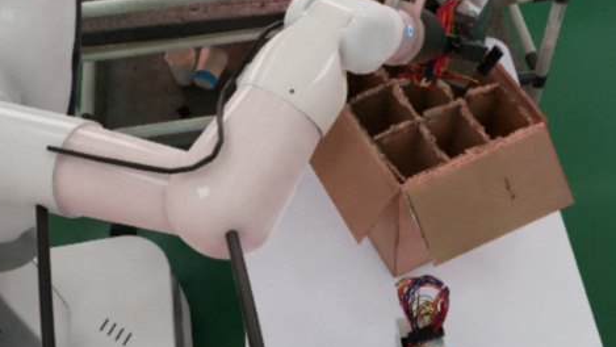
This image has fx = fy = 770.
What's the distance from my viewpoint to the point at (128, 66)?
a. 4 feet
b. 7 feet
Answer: b. 7 feet
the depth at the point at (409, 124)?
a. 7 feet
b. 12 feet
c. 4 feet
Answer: c. 4 feet
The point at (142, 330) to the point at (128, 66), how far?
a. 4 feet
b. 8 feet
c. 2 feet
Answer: c. 2 feet
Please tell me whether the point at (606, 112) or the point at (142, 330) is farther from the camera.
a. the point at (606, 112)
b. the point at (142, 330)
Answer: a. the point at (606, 112)
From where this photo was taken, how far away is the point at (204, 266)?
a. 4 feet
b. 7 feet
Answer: b. 7 feet
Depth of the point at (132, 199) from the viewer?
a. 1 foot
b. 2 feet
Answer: b. 2 feet
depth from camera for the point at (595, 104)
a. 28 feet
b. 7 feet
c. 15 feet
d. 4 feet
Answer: b. 7 feet
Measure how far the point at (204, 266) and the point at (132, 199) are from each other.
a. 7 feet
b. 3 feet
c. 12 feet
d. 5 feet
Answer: d. 5 feet
